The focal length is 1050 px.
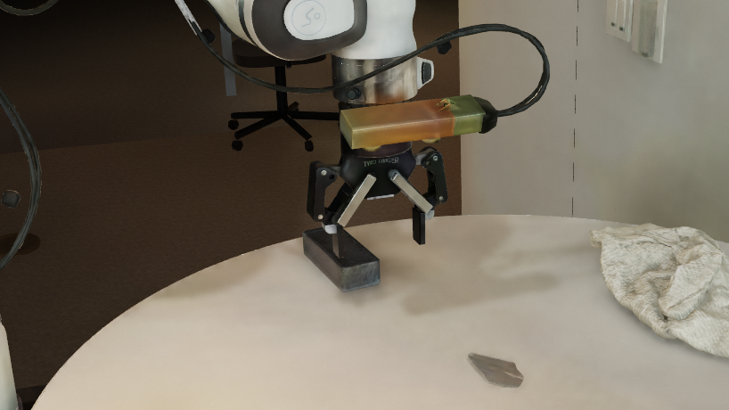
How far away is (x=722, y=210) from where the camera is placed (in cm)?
195.8

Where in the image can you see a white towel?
(685, 277)

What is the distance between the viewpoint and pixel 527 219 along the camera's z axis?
139.5cm

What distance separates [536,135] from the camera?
9.781 feet

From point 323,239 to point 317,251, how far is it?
1.01 inches

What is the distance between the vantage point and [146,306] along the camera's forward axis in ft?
3.921

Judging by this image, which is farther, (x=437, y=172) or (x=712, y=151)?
(x=712, y=151)

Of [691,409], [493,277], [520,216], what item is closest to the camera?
[691,409]

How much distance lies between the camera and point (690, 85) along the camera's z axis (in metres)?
2.027

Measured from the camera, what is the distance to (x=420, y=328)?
1.123m

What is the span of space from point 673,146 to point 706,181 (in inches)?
5.69

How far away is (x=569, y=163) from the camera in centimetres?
273.3

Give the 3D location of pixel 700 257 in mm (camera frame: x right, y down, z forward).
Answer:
(362, 56, 1139)

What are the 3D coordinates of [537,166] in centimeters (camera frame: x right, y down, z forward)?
(49.3, -11.0, 299.5)

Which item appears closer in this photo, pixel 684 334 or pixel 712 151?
pixel 684 334

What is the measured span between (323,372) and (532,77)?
204.6cm

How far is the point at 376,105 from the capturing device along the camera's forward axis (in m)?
1.062

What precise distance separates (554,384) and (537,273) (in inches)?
9.83
